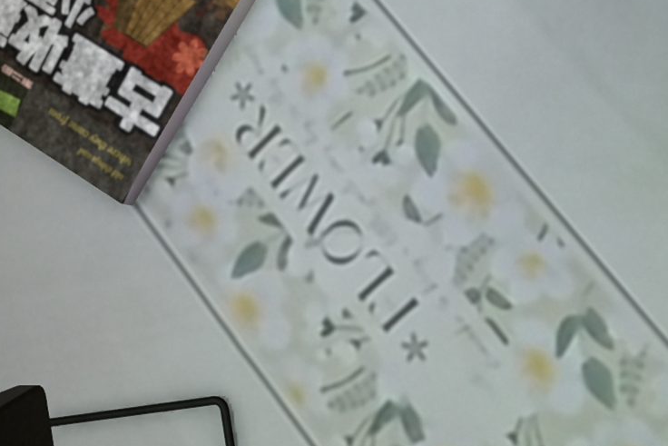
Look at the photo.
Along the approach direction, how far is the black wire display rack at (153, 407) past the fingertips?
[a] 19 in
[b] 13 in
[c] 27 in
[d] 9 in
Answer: b
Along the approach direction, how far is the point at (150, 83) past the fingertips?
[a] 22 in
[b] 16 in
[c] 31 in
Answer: b
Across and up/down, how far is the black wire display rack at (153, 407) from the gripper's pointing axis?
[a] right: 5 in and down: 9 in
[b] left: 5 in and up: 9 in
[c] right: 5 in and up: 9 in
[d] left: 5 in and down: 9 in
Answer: d
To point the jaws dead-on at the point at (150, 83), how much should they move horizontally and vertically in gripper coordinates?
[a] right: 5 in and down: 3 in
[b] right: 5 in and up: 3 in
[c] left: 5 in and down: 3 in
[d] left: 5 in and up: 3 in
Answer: c
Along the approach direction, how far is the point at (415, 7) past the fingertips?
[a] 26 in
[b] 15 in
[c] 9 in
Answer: b
